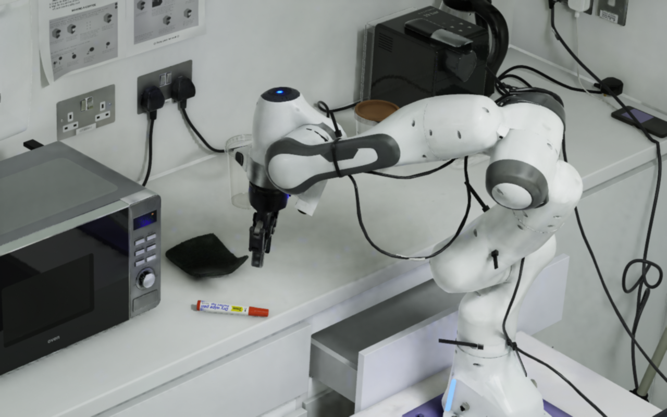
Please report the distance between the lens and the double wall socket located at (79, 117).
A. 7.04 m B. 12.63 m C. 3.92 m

C. 3.92 m

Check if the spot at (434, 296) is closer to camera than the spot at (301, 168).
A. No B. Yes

A. No

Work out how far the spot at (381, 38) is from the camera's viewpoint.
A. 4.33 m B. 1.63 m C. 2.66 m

A. 4.33 m

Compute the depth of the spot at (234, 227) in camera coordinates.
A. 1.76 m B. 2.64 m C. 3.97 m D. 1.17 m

C. 3.97 m

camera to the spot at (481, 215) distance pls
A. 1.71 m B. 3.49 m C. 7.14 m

B. 3.49 m

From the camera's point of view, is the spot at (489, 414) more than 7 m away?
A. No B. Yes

A. No

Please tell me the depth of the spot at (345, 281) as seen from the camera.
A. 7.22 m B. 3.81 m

B. 3.81 m

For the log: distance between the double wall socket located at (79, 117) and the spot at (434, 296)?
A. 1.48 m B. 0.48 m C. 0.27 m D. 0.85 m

D. 0.85 m

